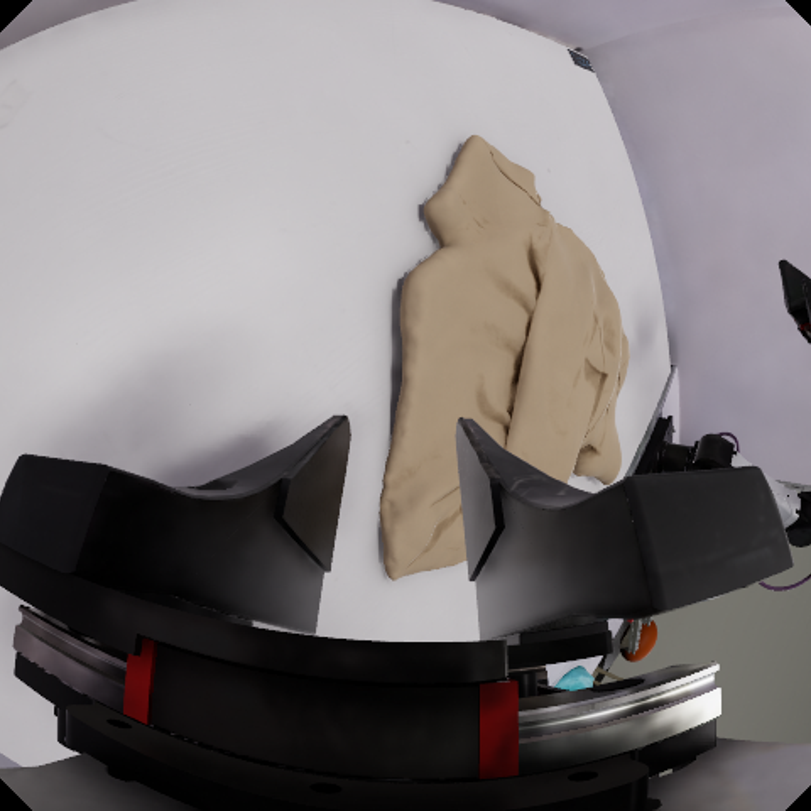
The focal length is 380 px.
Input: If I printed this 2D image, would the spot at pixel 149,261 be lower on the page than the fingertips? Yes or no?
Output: no
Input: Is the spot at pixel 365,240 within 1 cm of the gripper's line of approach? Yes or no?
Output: no
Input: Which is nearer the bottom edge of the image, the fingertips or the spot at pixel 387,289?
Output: the fingertips
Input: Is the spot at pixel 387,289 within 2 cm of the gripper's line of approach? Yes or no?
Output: no
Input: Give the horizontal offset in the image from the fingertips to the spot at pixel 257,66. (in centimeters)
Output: 9.4 to the left
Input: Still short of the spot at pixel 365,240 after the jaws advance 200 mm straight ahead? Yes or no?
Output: no
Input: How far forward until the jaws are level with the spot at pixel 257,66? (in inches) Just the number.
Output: 7.1
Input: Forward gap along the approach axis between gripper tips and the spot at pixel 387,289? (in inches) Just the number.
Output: 4.8
